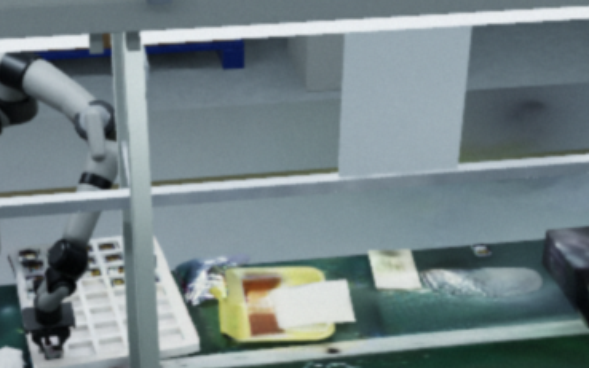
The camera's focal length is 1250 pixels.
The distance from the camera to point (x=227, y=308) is 9 feet.
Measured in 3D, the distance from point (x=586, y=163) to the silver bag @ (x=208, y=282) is 3 feet.
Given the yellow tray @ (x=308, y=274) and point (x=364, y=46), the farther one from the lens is the yellow tray @ (x=308, y=274).
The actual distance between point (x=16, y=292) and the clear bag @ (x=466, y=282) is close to 3 feet.
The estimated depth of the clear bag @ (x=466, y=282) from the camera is 9 feet.
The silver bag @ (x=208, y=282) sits 9 feet from the camera.
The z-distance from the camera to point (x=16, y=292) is 9 feet.
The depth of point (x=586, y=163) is 7 feet.
